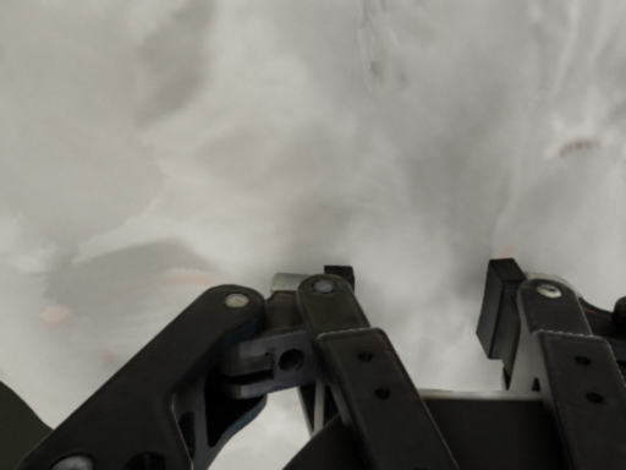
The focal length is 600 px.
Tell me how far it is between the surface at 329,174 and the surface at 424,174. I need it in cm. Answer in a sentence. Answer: Between the surface at 329,174 and the surface at 424,174, the distance is 2.1 centimetres.
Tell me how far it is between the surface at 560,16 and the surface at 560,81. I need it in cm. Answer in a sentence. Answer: Between the surface at 560,16 and the surface at 560,81, the distance is 1.4 centimetres.
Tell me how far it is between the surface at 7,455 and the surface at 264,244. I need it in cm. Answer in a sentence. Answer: Between the surface at 7,455 and the surface at 264,244, the distance is 81.8 centimetres.
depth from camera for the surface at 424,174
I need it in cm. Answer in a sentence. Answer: The surface at 424,174 is at a depth of 13.0 centimetres.
